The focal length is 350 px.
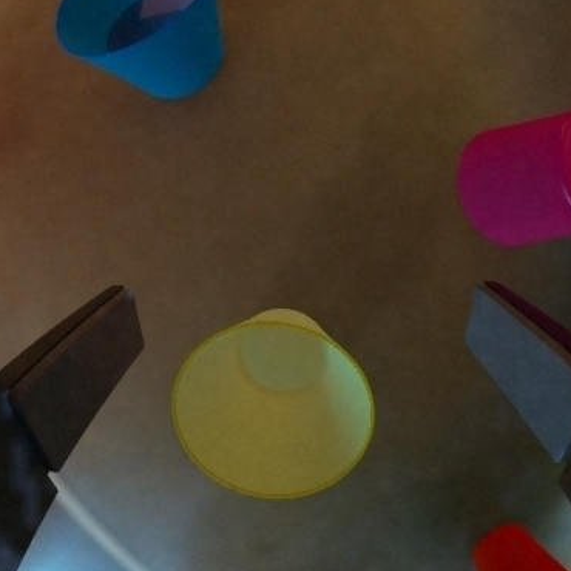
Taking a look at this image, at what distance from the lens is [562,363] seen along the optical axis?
4.6 centimetres

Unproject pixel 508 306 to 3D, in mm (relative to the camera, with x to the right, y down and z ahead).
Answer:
(51, 4, 68)

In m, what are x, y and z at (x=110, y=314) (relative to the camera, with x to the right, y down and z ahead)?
(-0.041, 0.006, 0.074)

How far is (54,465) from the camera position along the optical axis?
4.7 cm

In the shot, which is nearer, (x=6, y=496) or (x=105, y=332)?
(x=6, y=496)

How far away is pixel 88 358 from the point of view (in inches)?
2.51

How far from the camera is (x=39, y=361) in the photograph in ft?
0.168

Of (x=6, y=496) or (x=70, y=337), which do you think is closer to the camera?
(x=6, y=496)

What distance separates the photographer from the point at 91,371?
6.4 centimetres

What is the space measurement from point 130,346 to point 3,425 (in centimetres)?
4.4

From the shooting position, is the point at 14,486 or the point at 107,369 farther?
the point at 107,369

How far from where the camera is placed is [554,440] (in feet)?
0.146

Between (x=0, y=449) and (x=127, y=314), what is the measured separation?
0.049m

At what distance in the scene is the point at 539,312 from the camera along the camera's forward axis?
0.062 m

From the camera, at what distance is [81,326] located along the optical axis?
0.213ft
